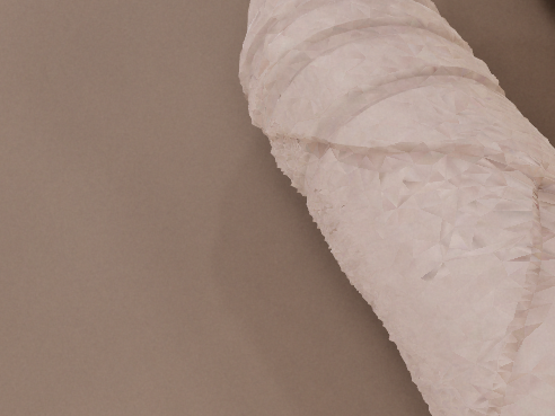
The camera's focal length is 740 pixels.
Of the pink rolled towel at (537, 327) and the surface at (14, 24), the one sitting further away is the surface at (14, 24).
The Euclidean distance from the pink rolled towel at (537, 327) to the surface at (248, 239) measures 5.3 in.
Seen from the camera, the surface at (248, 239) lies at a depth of 11.6 in.
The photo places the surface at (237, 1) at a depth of 13.3 in.
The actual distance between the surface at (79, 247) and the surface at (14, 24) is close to 5.0 in.
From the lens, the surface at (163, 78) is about 13.1 in away.
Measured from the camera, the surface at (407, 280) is 8.3 in away.
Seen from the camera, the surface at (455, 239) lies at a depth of 7.9 in.
